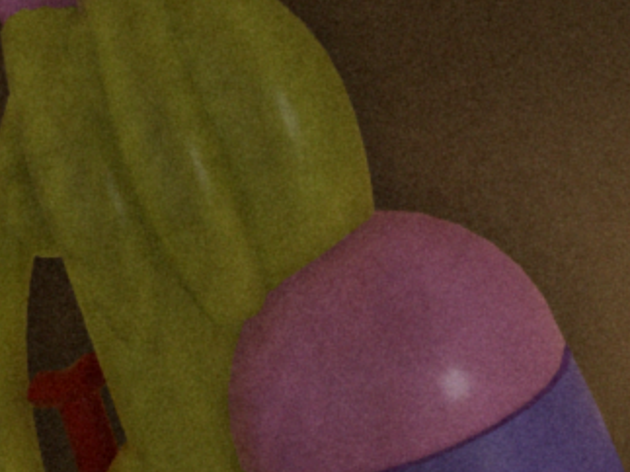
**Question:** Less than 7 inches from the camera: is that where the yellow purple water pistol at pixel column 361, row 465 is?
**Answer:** Yes

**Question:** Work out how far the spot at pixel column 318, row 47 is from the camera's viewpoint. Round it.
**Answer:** ~4 inches

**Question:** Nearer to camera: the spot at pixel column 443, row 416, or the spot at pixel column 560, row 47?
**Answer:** The spot at pixel column 443, row 416

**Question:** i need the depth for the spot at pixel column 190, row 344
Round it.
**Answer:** ~4 inches

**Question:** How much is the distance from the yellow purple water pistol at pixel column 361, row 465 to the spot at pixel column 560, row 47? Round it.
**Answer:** ~2 inches

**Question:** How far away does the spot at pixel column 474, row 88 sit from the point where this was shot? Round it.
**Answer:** ~5 inches

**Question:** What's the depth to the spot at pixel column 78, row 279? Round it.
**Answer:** ~4 inches

